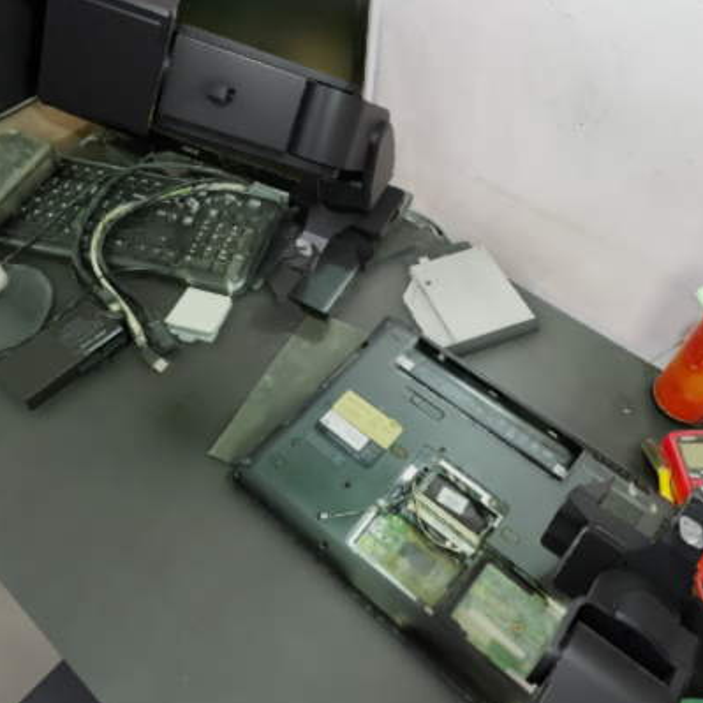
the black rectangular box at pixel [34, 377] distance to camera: 729 mm
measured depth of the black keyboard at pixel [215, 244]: 846 mm
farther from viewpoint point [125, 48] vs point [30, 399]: Point [30, 399]
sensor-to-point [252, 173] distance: 862 mm
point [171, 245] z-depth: 850 mm
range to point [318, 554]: 634 mm
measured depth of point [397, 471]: 660 mm
